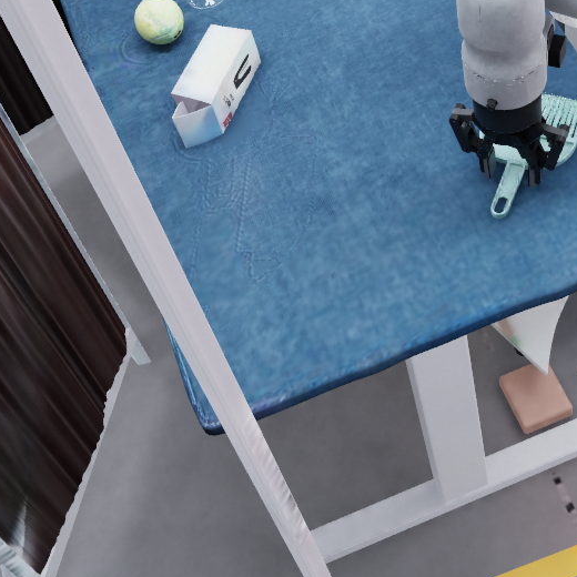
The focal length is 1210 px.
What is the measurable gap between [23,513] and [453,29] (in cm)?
94.3

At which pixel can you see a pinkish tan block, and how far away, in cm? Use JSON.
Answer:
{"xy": [528, 400], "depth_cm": 202.8}

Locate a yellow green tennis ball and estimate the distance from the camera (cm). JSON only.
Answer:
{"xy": [166, 26], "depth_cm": 161.4}

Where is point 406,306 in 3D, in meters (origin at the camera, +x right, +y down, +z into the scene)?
(0.133, 0.021, 1.363)

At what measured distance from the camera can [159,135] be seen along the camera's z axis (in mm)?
1571

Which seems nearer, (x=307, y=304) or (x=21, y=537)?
(x=307, y=304)

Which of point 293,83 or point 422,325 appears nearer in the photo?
point 422,325

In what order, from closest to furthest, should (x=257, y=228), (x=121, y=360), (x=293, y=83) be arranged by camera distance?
(x=257, y=228) < (x=293, y=83) < (x=121, y=360)

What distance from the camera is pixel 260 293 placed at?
4.629 feet

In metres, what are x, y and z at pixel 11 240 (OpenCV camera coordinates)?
(-0.385, -0.068, 1.723)

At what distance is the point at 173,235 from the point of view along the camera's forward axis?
1479mm

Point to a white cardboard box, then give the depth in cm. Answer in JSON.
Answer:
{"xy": [219, 59], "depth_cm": 154.1}

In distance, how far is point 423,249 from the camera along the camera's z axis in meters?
1.40

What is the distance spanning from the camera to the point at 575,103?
4.795 feet

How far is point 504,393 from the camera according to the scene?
6.779 ft

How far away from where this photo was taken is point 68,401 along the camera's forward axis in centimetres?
192.2

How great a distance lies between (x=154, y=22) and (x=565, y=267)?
64.6 cm

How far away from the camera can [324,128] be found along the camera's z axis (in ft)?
5.01

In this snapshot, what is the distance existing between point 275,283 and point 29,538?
70.3cm

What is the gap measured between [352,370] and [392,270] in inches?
5.24
